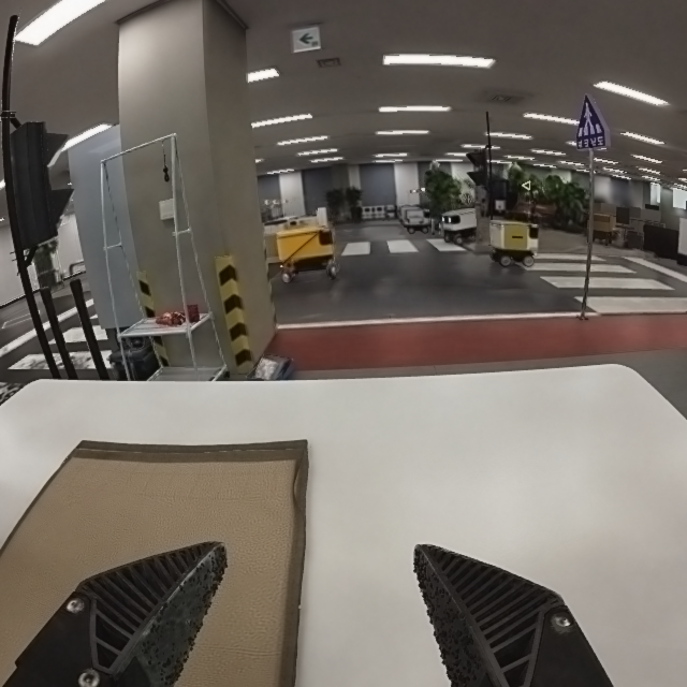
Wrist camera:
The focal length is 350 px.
[INFO] the rack @ (187,329) distance from viewpoint: 186.8cm.
[INFO] camera proximity the spot at (185,537) vs the spot at (373,663): The spot at (373,663).
[INFO] the spot at (181,419) to the spot at (567,656) depth separation: 39.5cm.
[INFO] the spot at (243,567) camera depth: 23.1cm.
[INFO] direct distance the spot at (623,578)–the rack @ (187,329): 204.7cm.
[INFO] camera range gap the spot at (647,494) over the spot at (623,578): 6.2cm.
